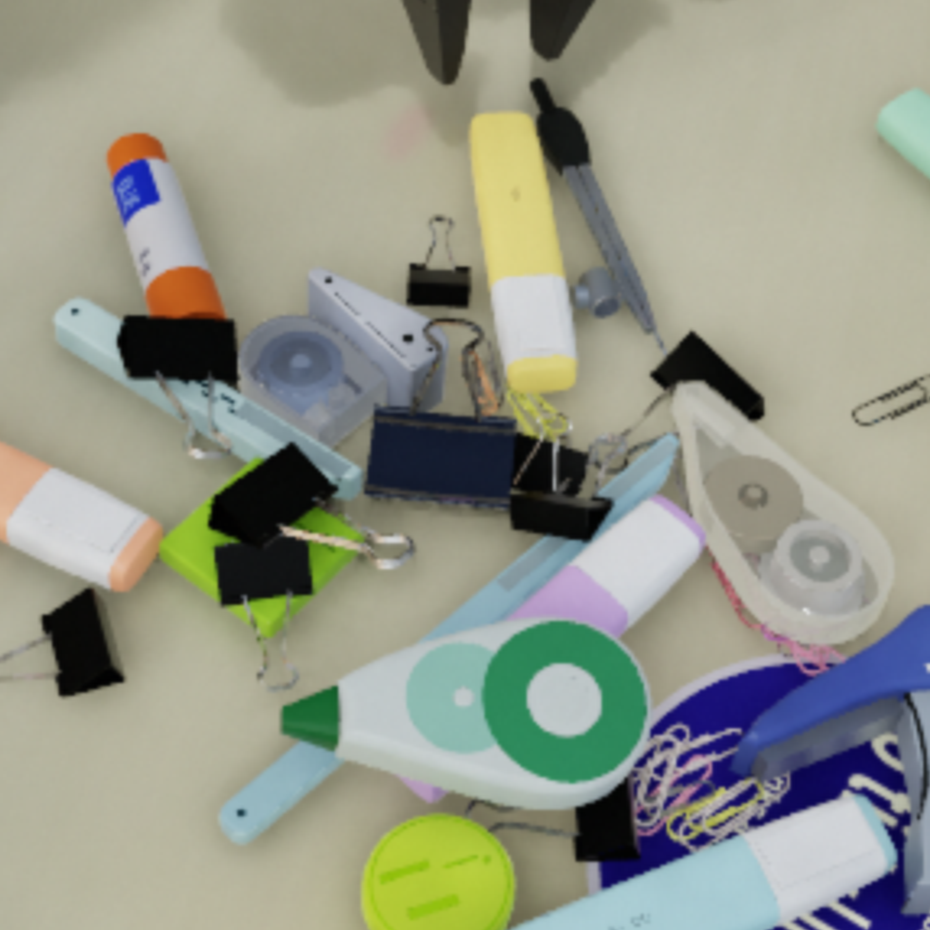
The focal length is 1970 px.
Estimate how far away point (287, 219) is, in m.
0.64
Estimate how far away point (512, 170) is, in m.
0.65
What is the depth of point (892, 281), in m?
0.66
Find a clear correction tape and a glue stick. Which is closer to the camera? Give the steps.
Clear correction tape: at (837, 590), depth ≈ 55.2 cm
Glue stick: at (138, 177), depth ≈ 61.6 cm
Compare the depths: 55.2 < 61.6
Closer: clear correction tape
